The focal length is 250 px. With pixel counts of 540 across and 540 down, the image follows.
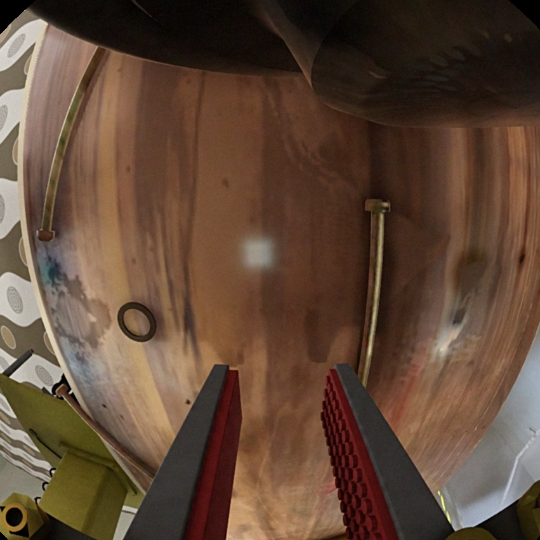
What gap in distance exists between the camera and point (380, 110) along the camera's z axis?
2.8 cm

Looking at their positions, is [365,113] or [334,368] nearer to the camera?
[365,113]

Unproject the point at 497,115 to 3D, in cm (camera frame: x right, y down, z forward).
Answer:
(3.6, -2.6, 2.3)

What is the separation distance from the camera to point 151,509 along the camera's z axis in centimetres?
2.5

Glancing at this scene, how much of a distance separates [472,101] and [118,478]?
28.25 inches

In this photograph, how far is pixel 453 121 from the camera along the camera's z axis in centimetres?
3.3

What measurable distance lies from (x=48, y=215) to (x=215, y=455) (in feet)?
0.337

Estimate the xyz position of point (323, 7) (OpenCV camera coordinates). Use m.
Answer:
(0.004, -0.021, 0.012)

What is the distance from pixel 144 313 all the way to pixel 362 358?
0.293ft

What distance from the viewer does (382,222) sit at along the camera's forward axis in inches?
3.15

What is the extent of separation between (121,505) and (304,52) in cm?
75.3

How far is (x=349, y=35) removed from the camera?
1.3 cm

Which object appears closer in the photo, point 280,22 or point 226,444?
point 280,22

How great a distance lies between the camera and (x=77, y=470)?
0.314 metres

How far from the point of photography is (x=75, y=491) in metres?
0.264

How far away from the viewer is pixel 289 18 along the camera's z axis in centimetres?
1.7

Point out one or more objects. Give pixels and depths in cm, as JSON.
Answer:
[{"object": "long brass bolt", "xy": [376, 276], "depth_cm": 8.5}, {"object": "small washer ring", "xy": [151, 328], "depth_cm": 9.1}]
